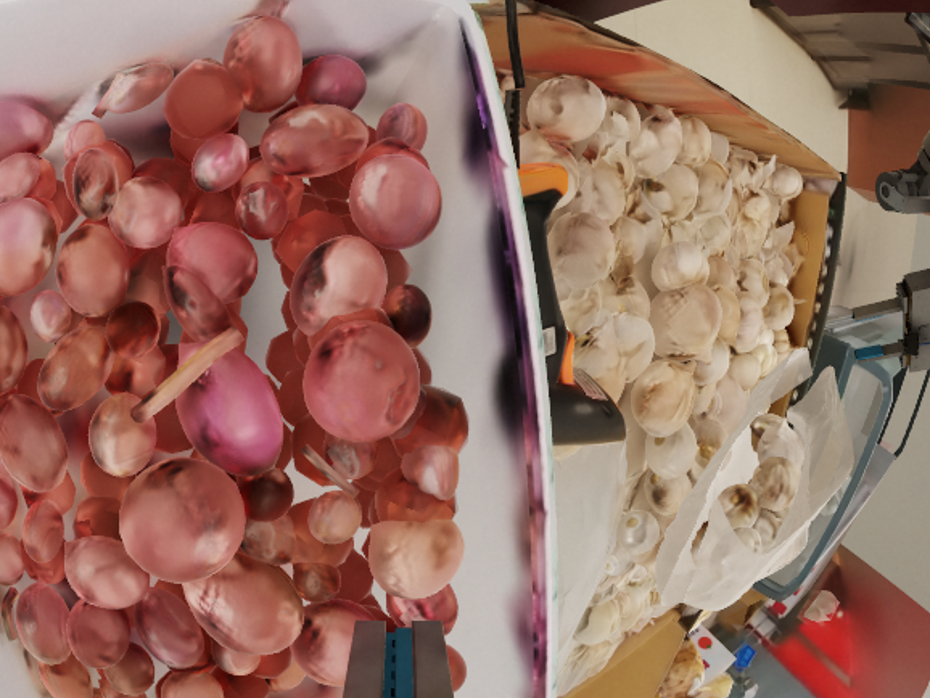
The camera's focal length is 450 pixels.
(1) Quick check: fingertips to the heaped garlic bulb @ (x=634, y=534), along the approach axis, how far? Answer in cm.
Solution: 27.2 cm
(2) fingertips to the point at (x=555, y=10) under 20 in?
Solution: yes
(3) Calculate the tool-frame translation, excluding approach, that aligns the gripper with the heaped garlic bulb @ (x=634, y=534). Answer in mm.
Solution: right: 226 mm, down: 165 mm
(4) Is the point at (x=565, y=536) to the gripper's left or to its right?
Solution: right
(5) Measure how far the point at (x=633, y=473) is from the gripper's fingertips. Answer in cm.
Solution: 39.4 cm
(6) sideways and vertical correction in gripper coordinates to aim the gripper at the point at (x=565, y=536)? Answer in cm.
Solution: right: 13.0 cm, down: 12.5 cm
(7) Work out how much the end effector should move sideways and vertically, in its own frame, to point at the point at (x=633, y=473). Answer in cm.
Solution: right: 22.8 cm, down: 11.2 cm
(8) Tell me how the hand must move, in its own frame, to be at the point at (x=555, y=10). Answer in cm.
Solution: right: 7.7 cm, up: 21.0 cm, forward: 13.1 cm
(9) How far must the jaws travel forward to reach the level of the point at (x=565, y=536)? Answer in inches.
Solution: 8.9 in
